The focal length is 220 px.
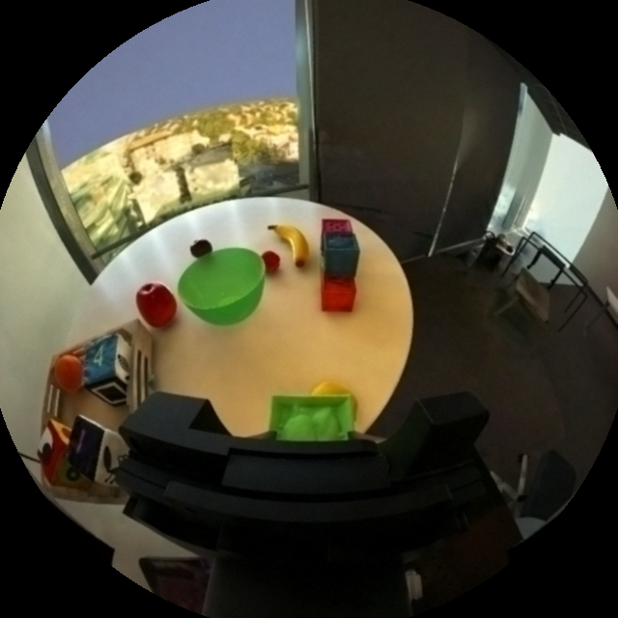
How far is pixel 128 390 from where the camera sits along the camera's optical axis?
0.757ft

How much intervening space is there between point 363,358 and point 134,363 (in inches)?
14.05

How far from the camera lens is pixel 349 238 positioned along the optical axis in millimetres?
357

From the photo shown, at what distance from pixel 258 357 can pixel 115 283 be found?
0.52m

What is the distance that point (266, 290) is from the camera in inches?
16.99

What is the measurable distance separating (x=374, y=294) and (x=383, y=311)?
43 mm

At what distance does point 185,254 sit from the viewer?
1.742 feet

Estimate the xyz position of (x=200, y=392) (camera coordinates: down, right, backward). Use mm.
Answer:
(125, -163, -293)

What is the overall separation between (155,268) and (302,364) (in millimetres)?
477

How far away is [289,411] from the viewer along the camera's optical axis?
13.5 centimetres

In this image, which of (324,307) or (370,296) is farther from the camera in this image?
(370,296)

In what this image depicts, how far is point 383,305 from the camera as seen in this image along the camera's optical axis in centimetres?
40.2

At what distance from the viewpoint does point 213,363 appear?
0.33 meters

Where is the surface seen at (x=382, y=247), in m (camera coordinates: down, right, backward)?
(-0.155, 0.186, -0.529)

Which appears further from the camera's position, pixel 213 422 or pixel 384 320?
pixel 384 320

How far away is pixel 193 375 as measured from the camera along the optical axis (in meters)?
0.31

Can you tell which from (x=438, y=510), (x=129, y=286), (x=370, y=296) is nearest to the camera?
(x=438, y=510)
